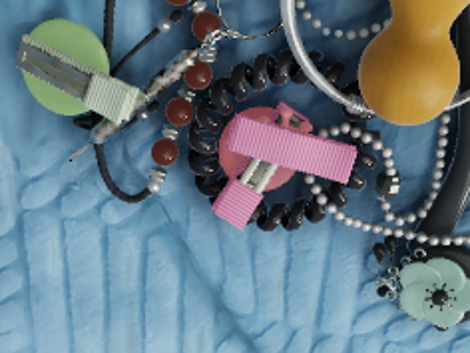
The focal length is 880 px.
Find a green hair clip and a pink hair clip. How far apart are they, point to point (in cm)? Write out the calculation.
Green hair clip: pixel (64, 86), depth ≈ 23.3 cm
Pink hair clip: pixel (295, 140), depth ≈ 23.9 cm
Difference across the image ≈ 6.3 cm
Depth difference = 23.9 − 23.3 = 0.6 cm
Distance = √(difference across the image² + depth difference²) = √(6.3² + 0.6²) = 6.3 cm
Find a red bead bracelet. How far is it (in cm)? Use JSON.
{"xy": [204, 74], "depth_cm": 23.6}
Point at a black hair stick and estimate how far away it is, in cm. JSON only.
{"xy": [449, 300], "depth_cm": 26.6}
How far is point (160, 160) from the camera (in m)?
0.25
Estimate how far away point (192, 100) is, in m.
0.24
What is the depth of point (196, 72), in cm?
23.6
